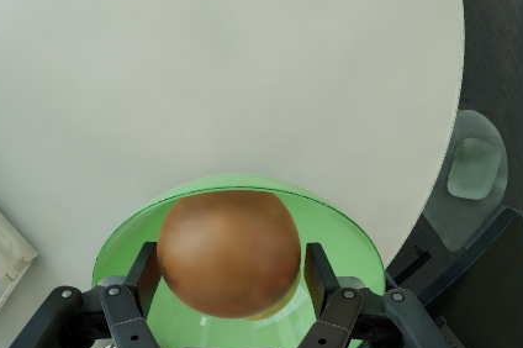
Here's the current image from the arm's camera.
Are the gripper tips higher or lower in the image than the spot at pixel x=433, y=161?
lower
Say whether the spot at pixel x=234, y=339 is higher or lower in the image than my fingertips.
lower
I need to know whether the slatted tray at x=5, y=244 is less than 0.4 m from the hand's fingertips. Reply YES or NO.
YES
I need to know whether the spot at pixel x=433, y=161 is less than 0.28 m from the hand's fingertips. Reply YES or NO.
YES
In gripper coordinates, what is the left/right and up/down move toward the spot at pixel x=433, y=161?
right: 0.155 m / up: 0.029 m
